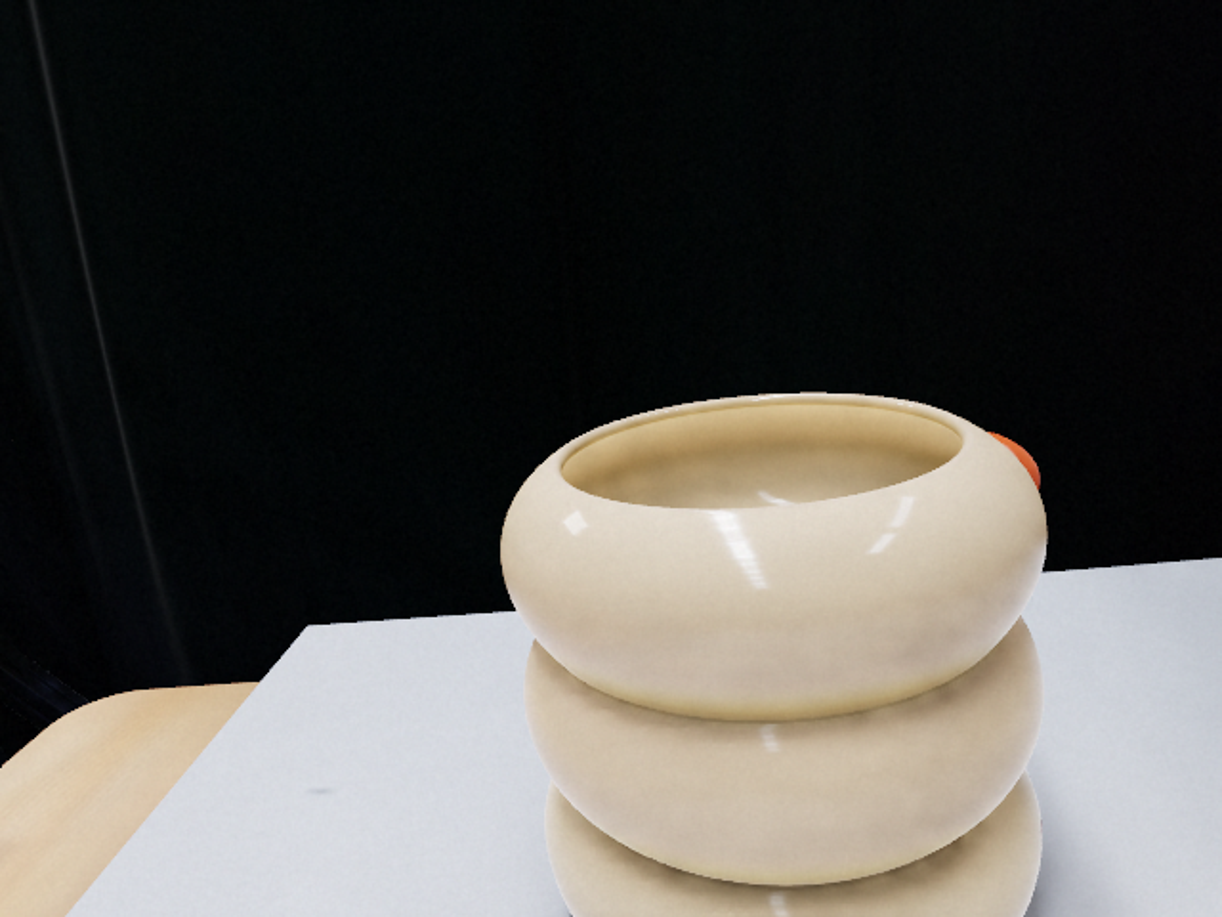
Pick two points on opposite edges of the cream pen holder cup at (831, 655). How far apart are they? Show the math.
Actual span: about 9.4 cm
Endpoints: (529, 655), (1038, 655)
Span in the image = 1038 - 529 = 509 px
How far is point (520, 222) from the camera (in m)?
1.067
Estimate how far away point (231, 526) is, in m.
1.226
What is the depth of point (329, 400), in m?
1.142
